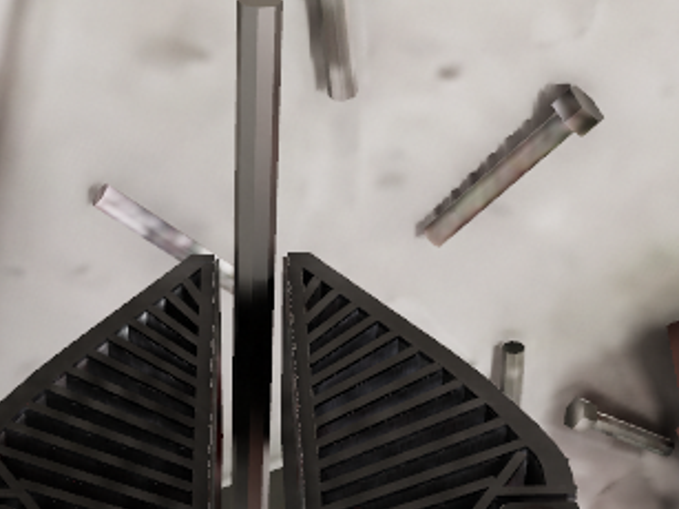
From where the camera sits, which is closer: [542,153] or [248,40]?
[248,40]

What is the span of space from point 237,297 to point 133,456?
0.105ft

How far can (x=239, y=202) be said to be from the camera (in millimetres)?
153

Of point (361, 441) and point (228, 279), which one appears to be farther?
point (228, 279)

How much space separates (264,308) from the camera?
16.0cm

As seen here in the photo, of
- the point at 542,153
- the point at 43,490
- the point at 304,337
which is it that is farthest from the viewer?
the point at 542,153

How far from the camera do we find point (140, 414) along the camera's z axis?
5.42 inches

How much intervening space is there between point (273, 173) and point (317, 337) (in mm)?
19

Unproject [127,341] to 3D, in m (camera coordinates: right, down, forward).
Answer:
(-0.022, 0.009, 0.146)

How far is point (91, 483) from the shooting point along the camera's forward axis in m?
0.13

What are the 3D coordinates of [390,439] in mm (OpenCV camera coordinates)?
(5, 17, 134)

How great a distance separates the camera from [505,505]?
0.13 meters

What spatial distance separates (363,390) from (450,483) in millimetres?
16

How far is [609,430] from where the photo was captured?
11.00 inches

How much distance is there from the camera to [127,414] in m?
0.14

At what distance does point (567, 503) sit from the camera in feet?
0.41
